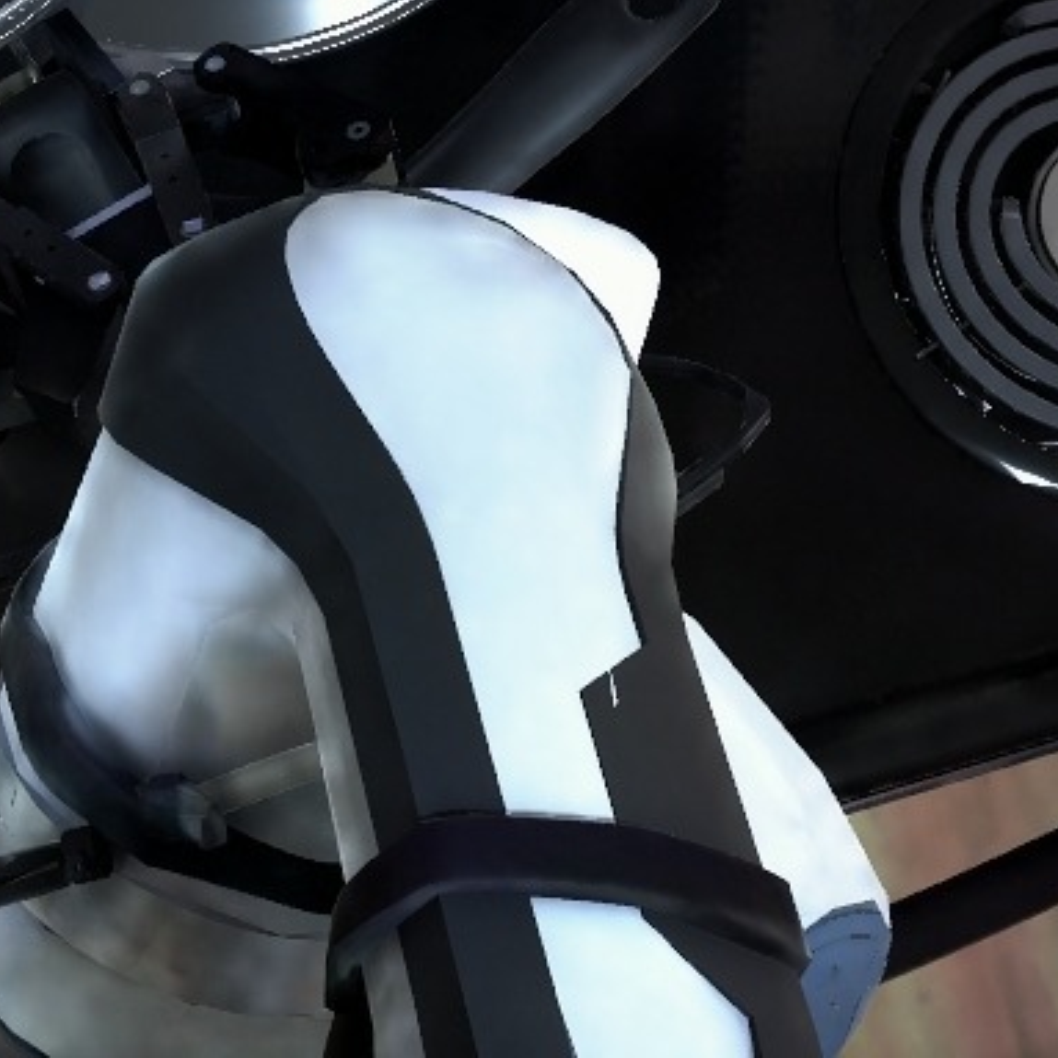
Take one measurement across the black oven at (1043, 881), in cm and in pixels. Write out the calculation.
Real span ≈ 2.3 cm
Endpoints: (1024, 842), (1055, 906)
Span in the image = √((1055 − 1024)² + (906 − 842)²) = 71 px
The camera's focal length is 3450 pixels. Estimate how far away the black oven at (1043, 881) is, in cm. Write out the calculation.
Distance from the camera = focal length × real span ÷ span in the image = 3450 × 2.3 ÷ 71 = 111.8 cm
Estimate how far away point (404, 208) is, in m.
0.60
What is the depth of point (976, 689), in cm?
106.7
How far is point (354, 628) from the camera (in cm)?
53.4
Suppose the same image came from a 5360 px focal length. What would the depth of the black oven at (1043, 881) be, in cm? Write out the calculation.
Distance from the camera = focal length × real span ÷ span in the image = 5360 × 2.3 ÷ 71 = 173.6 cm
